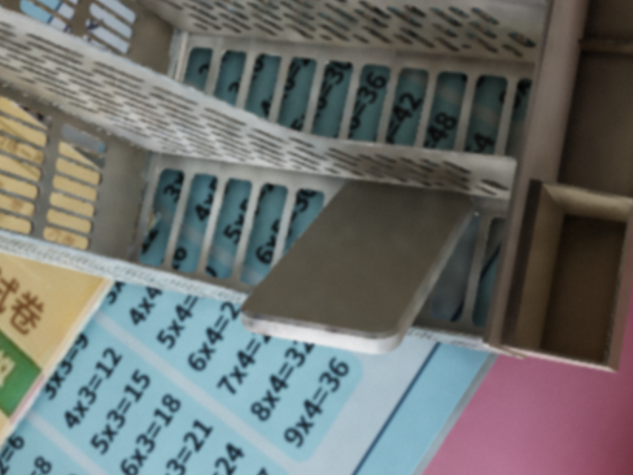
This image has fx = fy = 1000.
Distance from camera: which is greater, the point at (155, 175) or the point at (299, 266)? Return JSON. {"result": "point at (155, 175)"}
Distance from camera: which is greater, the grey phone at (373, 282) or the point at (503, 150)? Return JSON. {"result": "point at (503, 150)"}
Distance from camera: which is greater, the point at (418, 302) or the point at (576, 259)? Return JSON. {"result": "point at (576, 259)"}
Estimate the distance from the camera to the slotted plastic rack at (554, 198). Answer in cm. Return JSON. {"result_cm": 49.9}
Give me the range from the camera to the point at (361, 242). Answer in cm. Return JSON. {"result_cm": 50.5}
